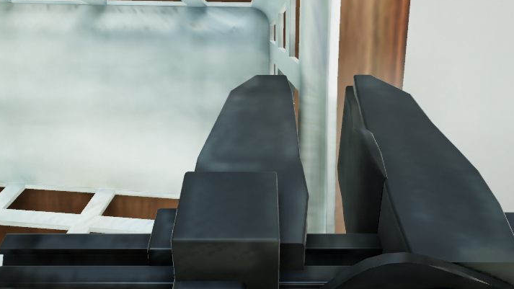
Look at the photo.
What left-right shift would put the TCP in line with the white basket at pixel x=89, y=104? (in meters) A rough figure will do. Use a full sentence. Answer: In the left-right direction, the white basket at pixel x=89, y=104 is displaced from the claw by 0.07 m to the left.
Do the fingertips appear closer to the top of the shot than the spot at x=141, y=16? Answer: No.
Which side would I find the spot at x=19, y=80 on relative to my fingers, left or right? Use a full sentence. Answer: In this image, the spot at x=19, y=80 sits on the gripper's left.
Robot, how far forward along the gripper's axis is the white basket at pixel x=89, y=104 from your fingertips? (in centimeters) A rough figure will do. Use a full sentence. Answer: Counting only the direction the gripper points, the white basket at pixel x=89, y=104 is ahead of the jaw tips by 5 cm.
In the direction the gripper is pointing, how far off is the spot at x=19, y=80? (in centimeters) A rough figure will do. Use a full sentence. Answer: Measured along the approach axis, the fingertips are short of the spot at x=19, y=80 by 5 cm.
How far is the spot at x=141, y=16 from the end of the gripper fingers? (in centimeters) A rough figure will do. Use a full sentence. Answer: The distance from the fingertips to the spot at x=141, y=16 is 7 cm.
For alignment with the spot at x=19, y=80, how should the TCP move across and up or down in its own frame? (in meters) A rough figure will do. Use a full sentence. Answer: In the gripper frame, pointing the fingers straight at the spot at x=19, y=80 calls for a shift of 0.09 m to the left and 0.02 m down.
